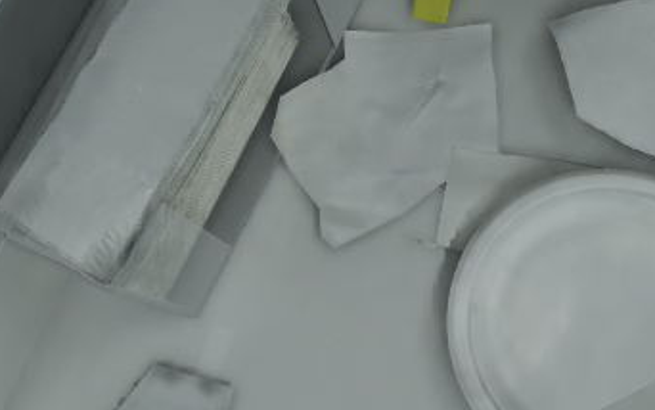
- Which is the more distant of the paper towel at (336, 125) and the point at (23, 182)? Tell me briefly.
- That's the paper towel at (336, 125).
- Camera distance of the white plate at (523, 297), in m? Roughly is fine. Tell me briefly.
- Around 0.61 metres.
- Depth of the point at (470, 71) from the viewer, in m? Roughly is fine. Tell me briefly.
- Roughly 0.65 metres from the viewpoint.
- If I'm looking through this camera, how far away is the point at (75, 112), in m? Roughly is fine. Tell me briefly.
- I'd estimate 0.52 metres.
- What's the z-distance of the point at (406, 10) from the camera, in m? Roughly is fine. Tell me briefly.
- Around 0.68 metres.
